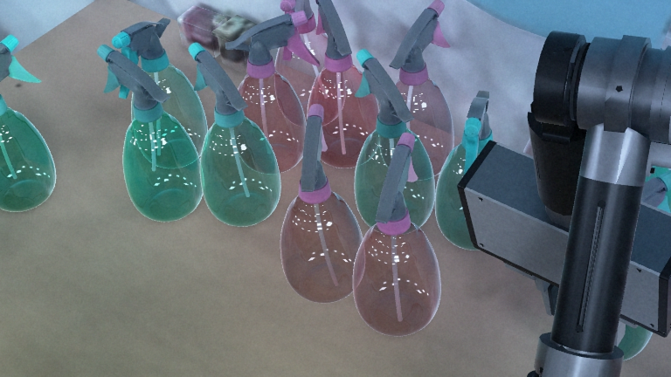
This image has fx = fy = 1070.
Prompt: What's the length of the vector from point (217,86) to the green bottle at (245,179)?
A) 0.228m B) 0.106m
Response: B)

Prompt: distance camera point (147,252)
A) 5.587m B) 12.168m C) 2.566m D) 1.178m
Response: D)

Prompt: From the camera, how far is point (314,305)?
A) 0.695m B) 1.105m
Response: B)

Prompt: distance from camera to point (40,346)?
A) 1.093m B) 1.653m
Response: A)

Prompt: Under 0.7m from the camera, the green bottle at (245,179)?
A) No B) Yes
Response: A)

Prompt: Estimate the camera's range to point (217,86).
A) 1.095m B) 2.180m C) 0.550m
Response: A)

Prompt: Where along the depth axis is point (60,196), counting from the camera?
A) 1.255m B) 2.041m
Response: A)

